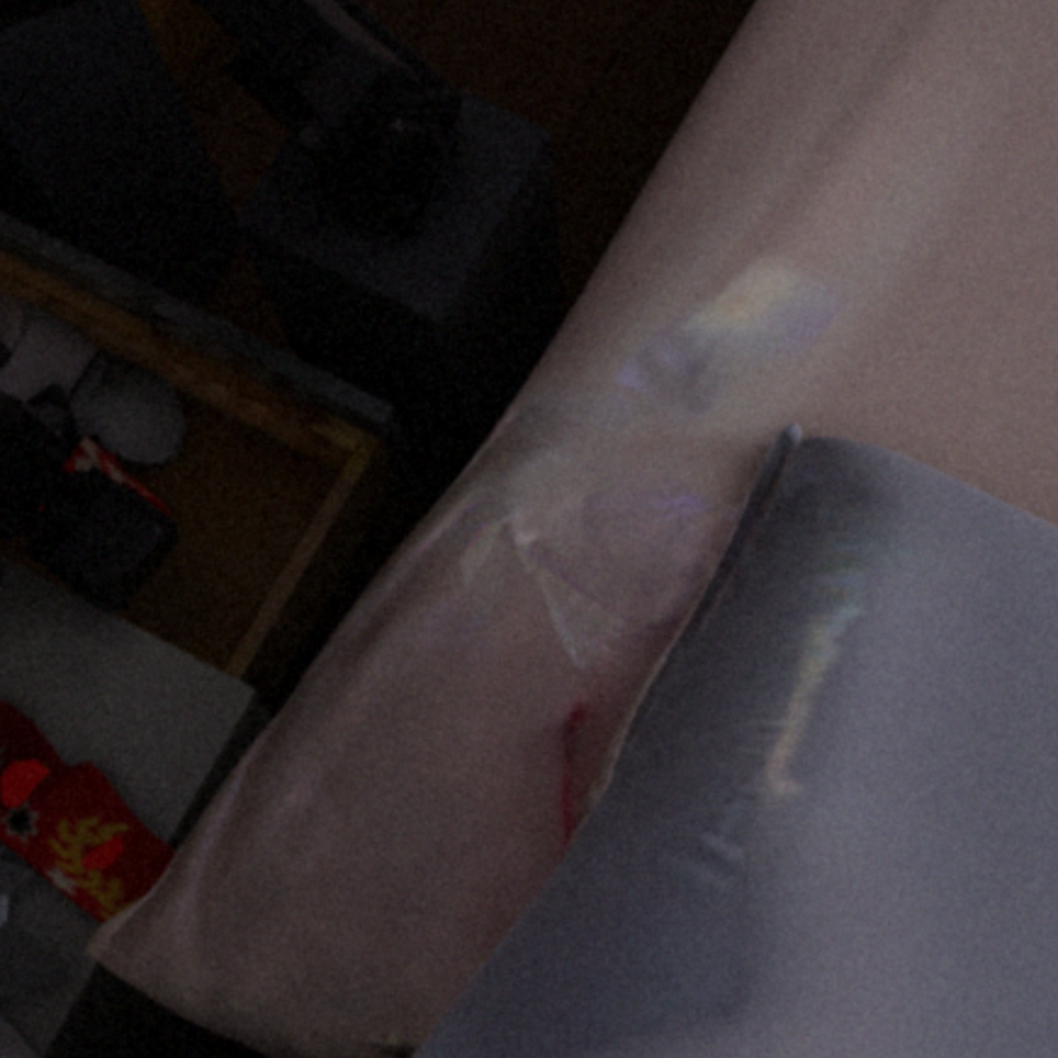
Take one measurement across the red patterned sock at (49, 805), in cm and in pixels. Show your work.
True span ≈ 6.1 cm
Edges: (14, 850), (86, 761)
Apparent span = √((86 − 14)² + (850 − 761)²) = 114 px
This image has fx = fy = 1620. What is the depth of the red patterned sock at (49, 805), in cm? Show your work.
Depth = focal length × true span / apparent span = 1620 × 6.1 / 114 = 86.7 cm
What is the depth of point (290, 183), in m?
0.970
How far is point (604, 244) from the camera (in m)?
1.415
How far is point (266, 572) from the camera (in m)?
1.039
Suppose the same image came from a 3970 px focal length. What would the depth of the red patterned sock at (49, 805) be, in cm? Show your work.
Depth = focal length × true span / apparent span = 3970 × 6.1 / 114 = 212.4 cm
